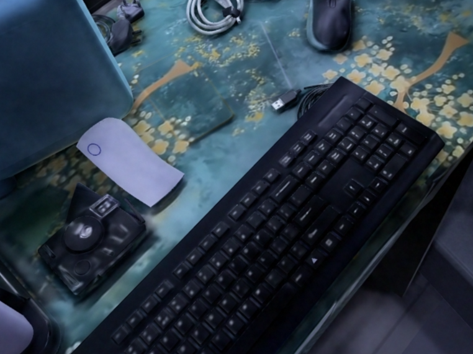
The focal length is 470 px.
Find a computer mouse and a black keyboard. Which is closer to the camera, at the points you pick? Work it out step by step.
Computer mouse: pixel (336, 26), depth ~ 61.7 cm
Black keyboard: pixel (339, 183), depth ~ 51.0 cm
Comparison: 51.0 < 61.7
Closer: black keyboard
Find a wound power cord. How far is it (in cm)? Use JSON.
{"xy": [131, 10], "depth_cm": 67.8}
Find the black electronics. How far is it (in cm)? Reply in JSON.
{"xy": [85, 229], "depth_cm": 51.3}
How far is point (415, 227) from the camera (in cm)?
90.4
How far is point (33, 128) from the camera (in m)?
0.518
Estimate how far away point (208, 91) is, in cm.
61.7
